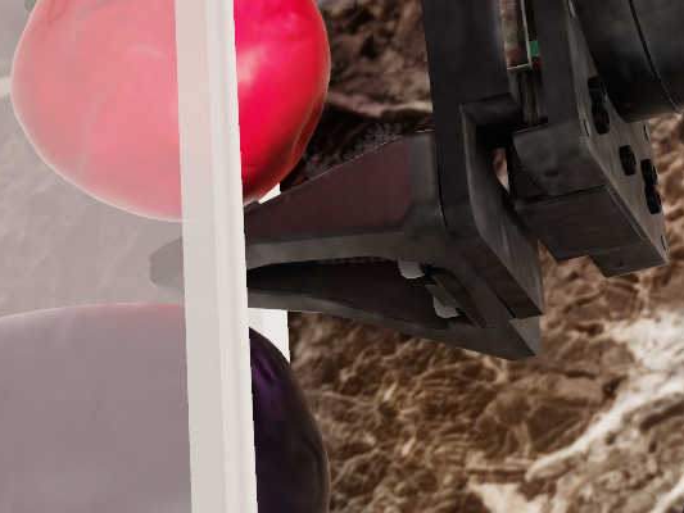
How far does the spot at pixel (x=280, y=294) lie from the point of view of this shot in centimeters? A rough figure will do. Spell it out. forty-four centimetres
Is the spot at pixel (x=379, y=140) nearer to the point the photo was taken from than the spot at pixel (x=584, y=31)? no
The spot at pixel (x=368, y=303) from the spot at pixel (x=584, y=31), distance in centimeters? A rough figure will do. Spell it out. seven centimetres
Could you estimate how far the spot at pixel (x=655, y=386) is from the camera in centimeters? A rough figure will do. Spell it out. forty-seven centimetres
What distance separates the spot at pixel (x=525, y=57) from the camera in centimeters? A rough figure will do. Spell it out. thirty-nine centimetres
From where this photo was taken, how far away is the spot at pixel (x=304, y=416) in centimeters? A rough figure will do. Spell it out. thirty-nine centimetres
